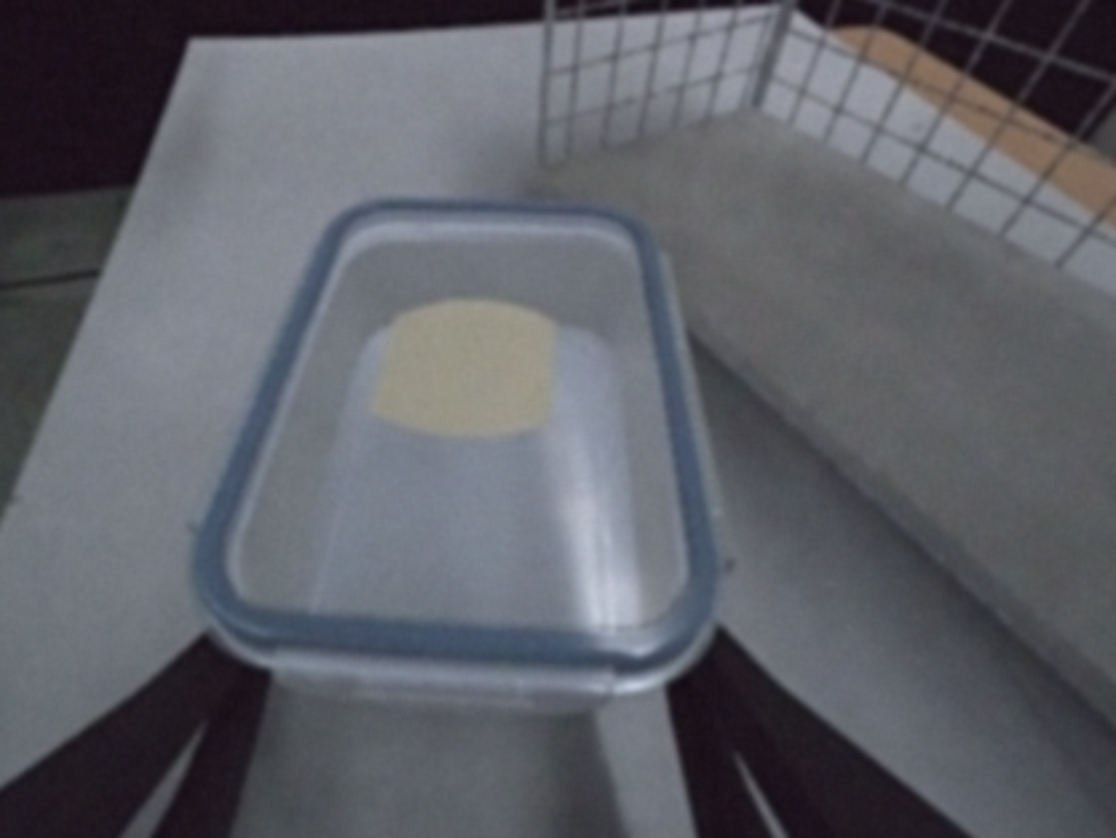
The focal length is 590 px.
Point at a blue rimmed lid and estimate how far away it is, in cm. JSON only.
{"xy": [442, 408], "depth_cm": 11.7}
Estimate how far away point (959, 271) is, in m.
0.25
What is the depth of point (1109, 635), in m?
0.15
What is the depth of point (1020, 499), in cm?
17.8
